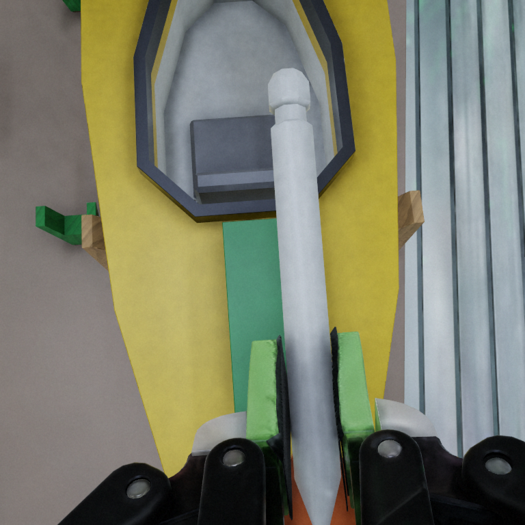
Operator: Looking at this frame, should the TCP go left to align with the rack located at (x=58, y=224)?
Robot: Yes
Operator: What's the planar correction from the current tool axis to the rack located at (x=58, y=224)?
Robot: 13.9cm left, 4.1cm down
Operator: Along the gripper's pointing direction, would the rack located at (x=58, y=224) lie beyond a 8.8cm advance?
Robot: Yes
